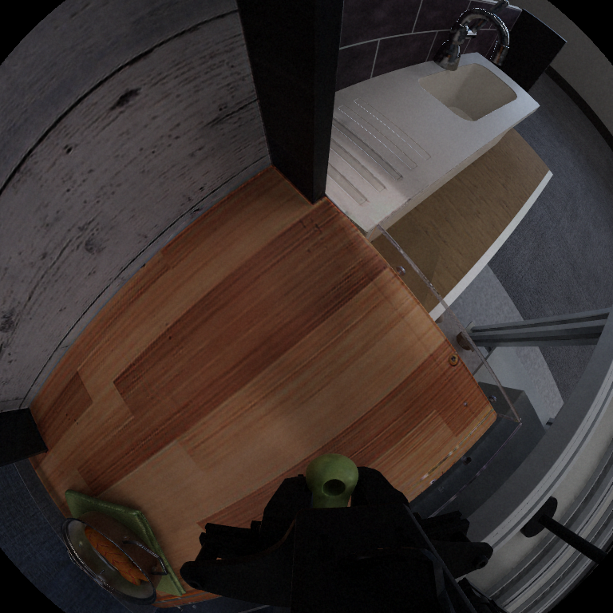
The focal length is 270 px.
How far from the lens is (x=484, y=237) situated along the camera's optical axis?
294mm

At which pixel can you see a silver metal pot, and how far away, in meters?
(142, 550), 0.118 meters

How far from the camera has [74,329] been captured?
0.151 m

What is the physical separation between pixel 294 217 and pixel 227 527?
6.78 inches

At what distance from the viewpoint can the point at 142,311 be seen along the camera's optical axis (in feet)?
0.533

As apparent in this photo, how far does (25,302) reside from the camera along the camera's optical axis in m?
0.094

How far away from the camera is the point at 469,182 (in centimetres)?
30.4

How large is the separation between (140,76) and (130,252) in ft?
0.366

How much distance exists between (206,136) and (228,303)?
99mm

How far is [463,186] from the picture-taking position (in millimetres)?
303

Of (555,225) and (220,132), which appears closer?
(220,132)

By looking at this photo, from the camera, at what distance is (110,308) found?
16.3 cm

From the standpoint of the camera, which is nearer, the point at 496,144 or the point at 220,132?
the point at 220,132

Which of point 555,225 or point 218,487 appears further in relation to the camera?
point 555,225

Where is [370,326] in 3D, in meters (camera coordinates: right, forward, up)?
(0.039, 0.160, -0.012)

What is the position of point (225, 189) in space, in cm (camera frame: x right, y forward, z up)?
(-5.5, 16.5, 7.9)

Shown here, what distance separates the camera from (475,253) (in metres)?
0.291

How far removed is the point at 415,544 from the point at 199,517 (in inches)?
7.16
